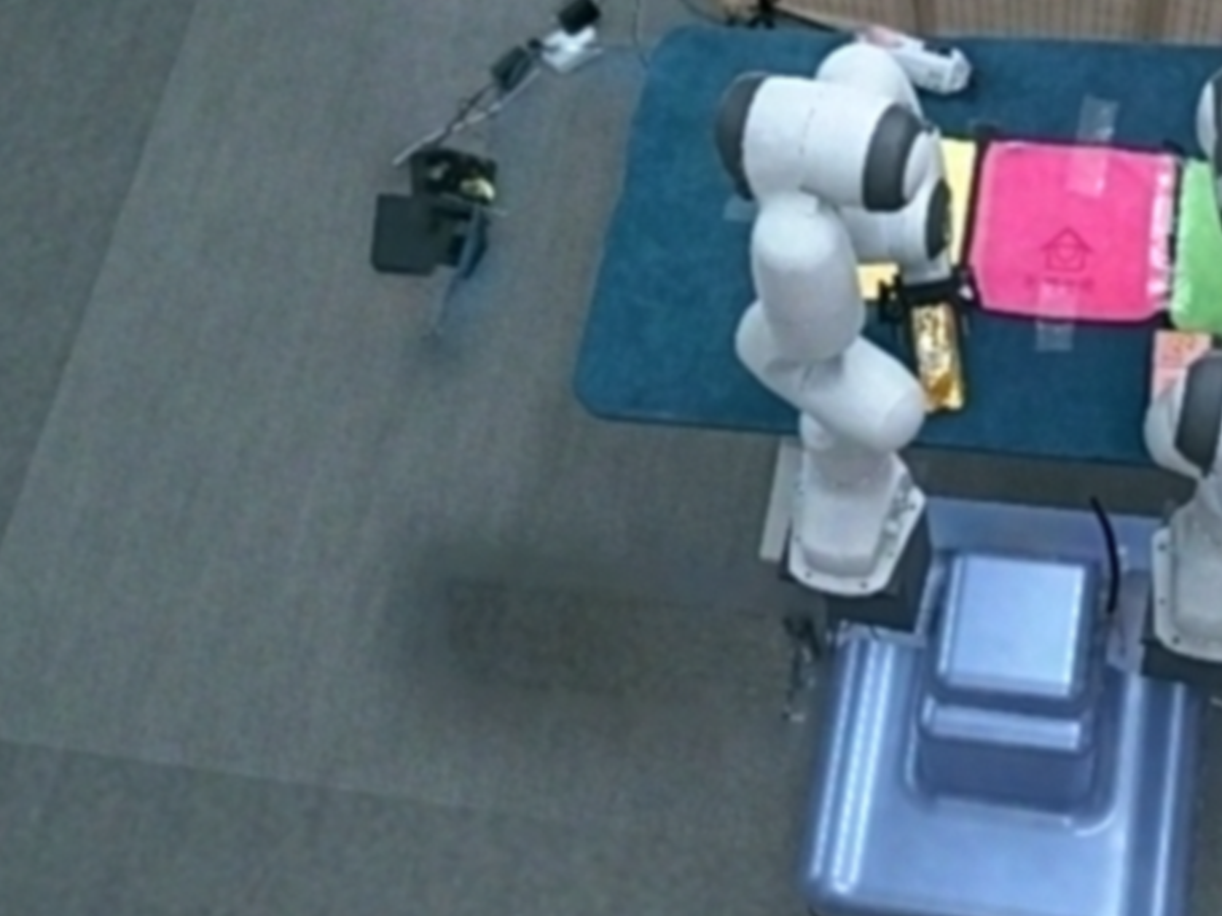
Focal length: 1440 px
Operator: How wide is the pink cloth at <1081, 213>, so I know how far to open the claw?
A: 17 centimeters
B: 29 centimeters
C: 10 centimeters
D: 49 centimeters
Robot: B
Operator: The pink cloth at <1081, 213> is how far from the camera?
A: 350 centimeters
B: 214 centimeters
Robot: B
